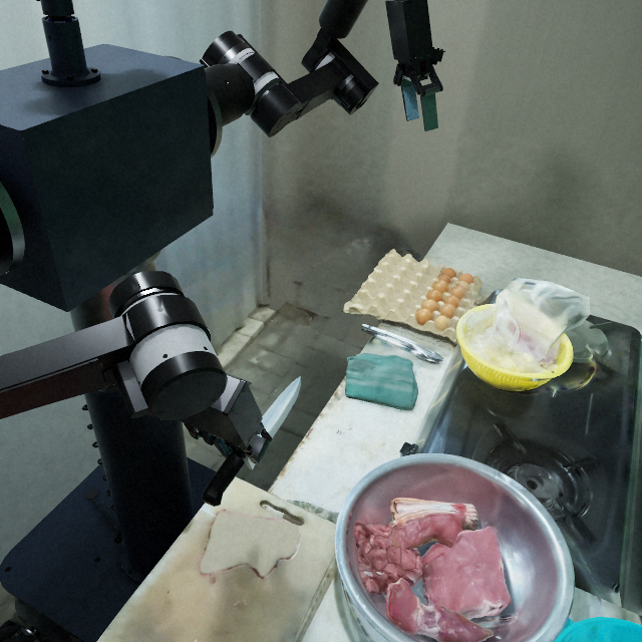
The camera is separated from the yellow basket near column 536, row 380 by 105.1 cm.
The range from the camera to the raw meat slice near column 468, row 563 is 81.6 cm.
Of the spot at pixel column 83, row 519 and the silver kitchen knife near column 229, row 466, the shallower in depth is the silver kitchen knife near column 229, row 466.
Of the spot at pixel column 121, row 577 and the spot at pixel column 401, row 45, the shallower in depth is the spot at pixel column 401, row 45.
